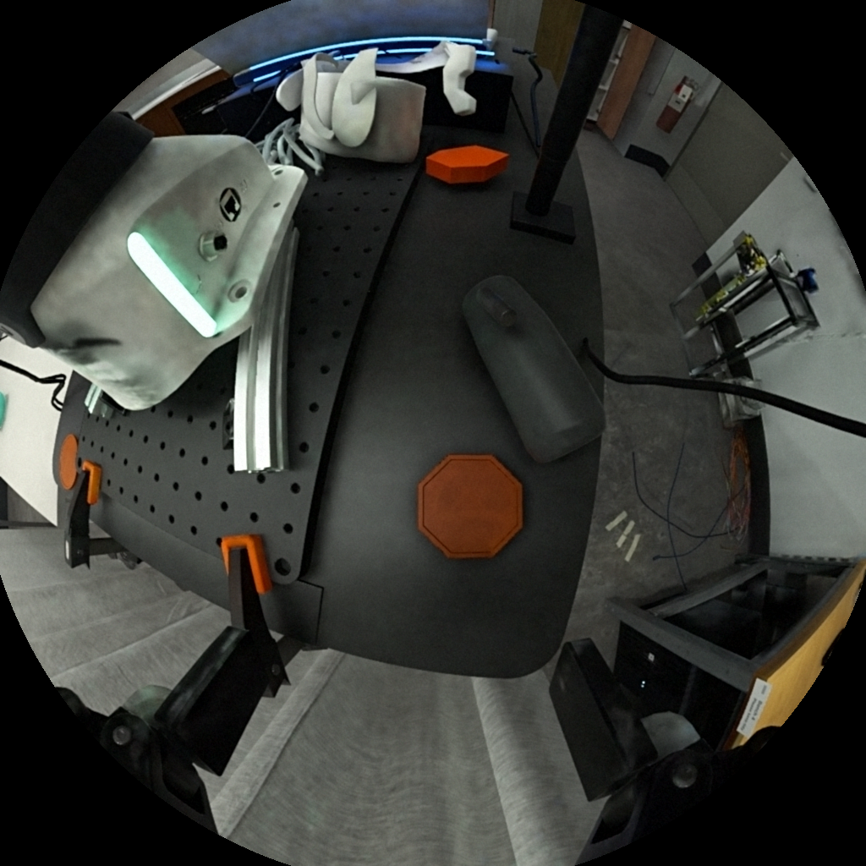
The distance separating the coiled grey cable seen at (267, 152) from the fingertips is 41.9 centimeters.
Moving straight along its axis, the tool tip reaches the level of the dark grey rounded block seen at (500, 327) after 10.7 centimeters.
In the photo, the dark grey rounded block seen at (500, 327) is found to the right of the gripper.
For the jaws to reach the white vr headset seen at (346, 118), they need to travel 6.3 centimeters to the left, 30.2 centimeters up and 12.6 centimeters forward.
